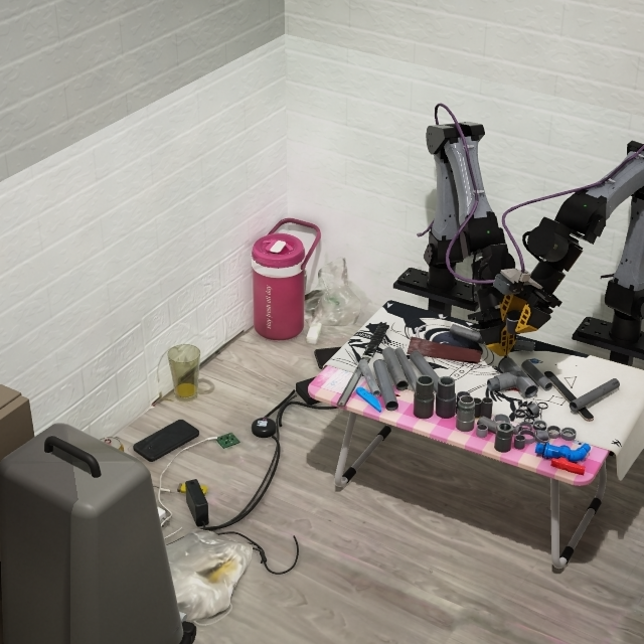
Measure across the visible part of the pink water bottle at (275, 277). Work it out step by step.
Actual size ≈ 13.5 cm
Edge pixels: (252, 273), (304, 283)
Apparent size = √((304 - 252)² + (283 - 273)²) = 53 px
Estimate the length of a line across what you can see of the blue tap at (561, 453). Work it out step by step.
Actual size ≈ 9.2 cm
Edge pixels: (535, 447), (583, 459)
Apparent size = √((583 - 535)² + (459 - 447)²) = 49 px
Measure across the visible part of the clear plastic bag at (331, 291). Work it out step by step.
Actual size ≈ 16.9 cm
Edge pixels: (331, 261), (332, 325)
Apparent size = √((332 - 331)² + (325 - 261)²) = 64 px
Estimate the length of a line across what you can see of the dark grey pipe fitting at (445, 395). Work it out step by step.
Actual size ≈ 8.5 cm
Edge pixels: (445, 376), (445, 418)
Apparent size = 418 - 376 = 42 px
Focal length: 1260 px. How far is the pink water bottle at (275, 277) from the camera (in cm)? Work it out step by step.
Distance = focal length × actual size / apparent size = 1260 × 13.5 / 53 = 320.9 cm
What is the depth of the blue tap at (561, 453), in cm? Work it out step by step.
Distance = focal length × actual size / apparent size = 1260 × 9.2 / 49 = 236.6 cm
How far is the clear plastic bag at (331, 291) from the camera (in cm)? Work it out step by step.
Distance = focal length × actual size / apparent size = 1260 × 16.9 / 64 = 332.7 cm
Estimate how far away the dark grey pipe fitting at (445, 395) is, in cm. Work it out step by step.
Distance = focal length × actual size / apparent size = 1260 × 8.5 / 42 = 255.0 cm
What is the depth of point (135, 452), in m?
2.882
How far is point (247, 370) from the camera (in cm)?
315.8
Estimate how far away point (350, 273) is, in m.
3.290
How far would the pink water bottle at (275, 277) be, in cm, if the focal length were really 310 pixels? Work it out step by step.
Distance = focal length × actual size / apparent size = 310 × 13.5 / 53 = 79.0 cm
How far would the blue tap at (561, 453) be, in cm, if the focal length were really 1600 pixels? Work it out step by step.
Distance = focal length × actual size / apparent size = 1600 × 9.2 / 49 = 300.4 cm
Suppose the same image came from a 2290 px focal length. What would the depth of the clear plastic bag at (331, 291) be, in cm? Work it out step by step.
Distance = focal length × actual size / apparent size = 2290 × 16.9 / 64 = 604.7 cm
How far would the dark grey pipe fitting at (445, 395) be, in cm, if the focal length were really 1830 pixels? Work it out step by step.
Distance = focal length × actual size / apparent size = 1830 × 8.5 / 42 = 370.4 cm
